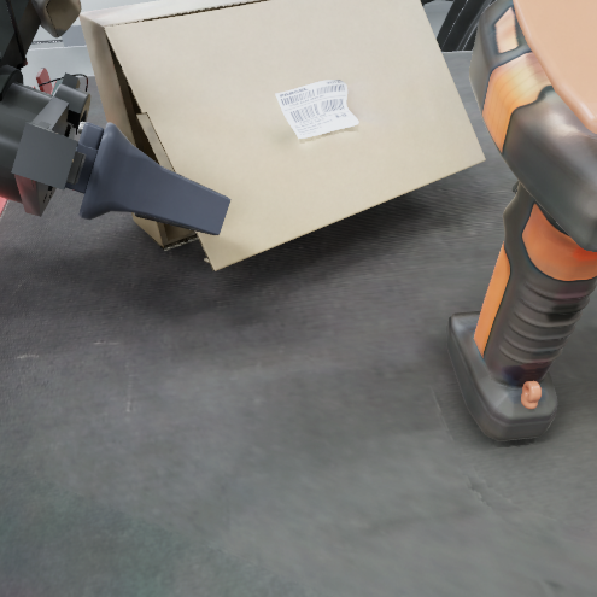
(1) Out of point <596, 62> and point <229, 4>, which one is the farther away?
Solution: Probably point <229, 4>.
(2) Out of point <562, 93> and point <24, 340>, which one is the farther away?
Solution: Probably point <24, 340>.
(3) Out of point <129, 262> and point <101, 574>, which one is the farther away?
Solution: Probably point <129, 262>.
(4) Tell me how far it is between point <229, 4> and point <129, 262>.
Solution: Looks like 7.3 inches.
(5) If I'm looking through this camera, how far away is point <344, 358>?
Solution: Around 12.3 inches.
